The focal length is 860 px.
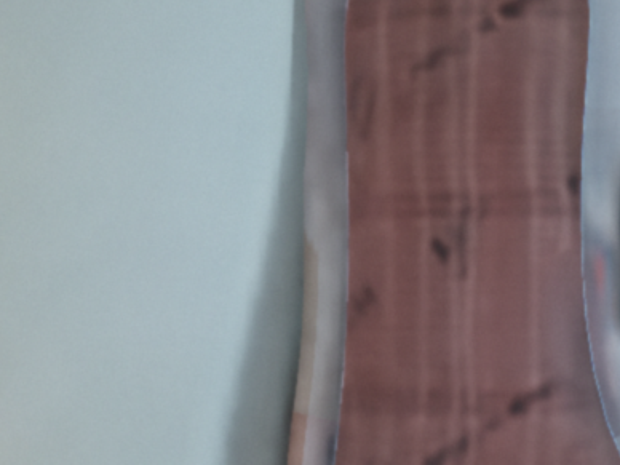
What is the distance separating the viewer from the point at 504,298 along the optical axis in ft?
0.634

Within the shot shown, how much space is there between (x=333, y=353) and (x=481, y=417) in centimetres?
3.5

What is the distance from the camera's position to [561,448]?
192 mm

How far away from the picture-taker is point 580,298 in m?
0.194

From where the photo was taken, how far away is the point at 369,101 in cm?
19.7

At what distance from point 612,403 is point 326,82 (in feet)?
0.314

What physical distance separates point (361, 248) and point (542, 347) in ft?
0.144

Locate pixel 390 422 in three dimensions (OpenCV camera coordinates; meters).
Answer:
(0.017, 0.042, 0.193)

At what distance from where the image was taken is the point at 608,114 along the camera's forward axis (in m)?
0.203

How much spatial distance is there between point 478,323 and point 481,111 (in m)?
0.047

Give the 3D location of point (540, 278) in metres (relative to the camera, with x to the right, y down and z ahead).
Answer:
(0.050, 0.010, 0.194)

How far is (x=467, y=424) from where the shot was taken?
0.192 m

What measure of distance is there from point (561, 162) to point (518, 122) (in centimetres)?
1.3

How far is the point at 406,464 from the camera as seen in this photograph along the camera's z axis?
193 millimetres

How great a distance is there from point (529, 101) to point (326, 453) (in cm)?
9.2

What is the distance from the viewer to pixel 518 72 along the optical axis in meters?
0.196

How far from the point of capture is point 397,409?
0.634 feet

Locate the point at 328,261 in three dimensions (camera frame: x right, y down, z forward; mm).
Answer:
(4, 7, 203)
